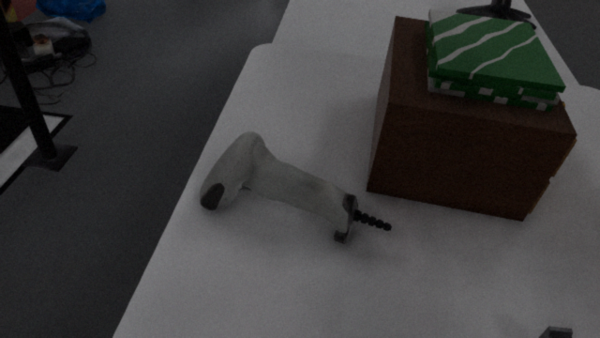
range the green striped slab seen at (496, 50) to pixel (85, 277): 1.212m.
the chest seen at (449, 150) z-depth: 0.444m.
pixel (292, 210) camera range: 0.473m.
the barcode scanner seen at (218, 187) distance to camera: 0.427m.
